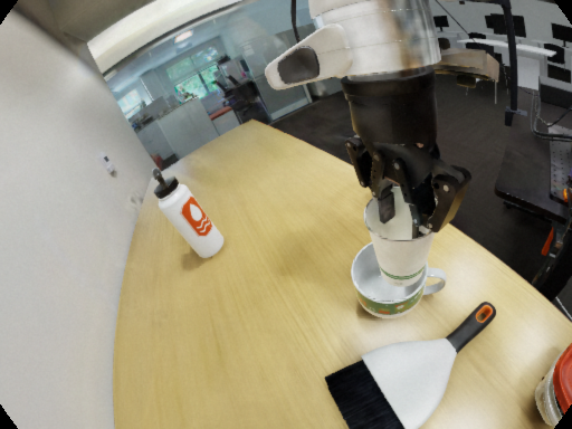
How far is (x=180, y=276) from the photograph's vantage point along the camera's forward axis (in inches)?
24.27

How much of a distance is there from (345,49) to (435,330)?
39.0 centimetres

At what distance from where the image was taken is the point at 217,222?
0.754 metres

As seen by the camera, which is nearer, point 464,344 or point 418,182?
point 418,182

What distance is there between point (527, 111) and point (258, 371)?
1.201 m

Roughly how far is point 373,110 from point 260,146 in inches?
41.14

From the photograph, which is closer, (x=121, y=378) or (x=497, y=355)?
(x=497, y=355)

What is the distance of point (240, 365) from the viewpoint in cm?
36.7

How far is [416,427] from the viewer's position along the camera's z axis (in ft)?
0.595

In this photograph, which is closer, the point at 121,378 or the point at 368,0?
the point at 368,0

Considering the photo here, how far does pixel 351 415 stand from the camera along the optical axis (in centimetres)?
23.6

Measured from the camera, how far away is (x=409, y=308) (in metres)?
0.300

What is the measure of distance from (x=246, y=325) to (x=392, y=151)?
40.9cm

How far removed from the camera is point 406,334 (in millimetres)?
310

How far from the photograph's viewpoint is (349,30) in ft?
0.350

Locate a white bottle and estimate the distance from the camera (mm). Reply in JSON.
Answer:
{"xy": [192, 215], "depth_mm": 558}

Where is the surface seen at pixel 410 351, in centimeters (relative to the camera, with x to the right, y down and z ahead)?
(17.8, 19.5, 26.5)

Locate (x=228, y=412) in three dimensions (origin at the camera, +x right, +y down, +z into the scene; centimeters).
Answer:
(-9.9, 34.2, 29.8)
